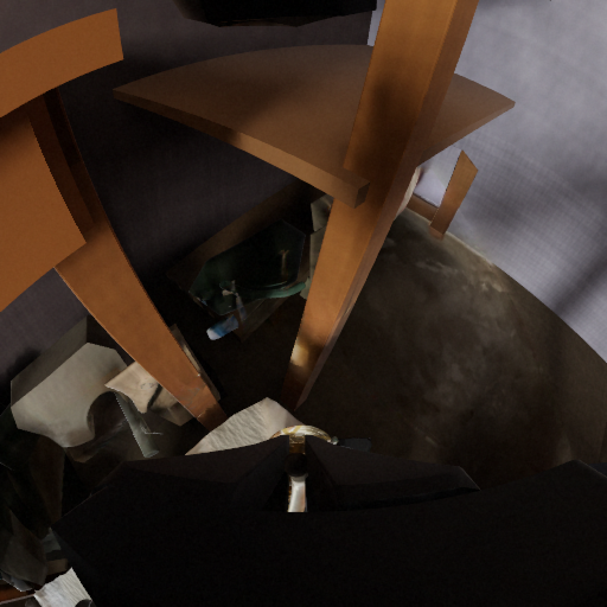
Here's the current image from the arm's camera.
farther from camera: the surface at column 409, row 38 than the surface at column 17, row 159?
Yes

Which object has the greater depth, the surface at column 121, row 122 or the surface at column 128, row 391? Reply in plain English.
The surface at column 121, row 122, it's more distant.

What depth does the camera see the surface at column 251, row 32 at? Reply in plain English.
The camera is 58.4 centimeters from the surface at column 251, row 32.

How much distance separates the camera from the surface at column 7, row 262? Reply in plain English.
10.3 centimeters.

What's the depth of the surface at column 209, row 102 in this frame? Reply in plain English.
I'd say 35.7 centimeters.

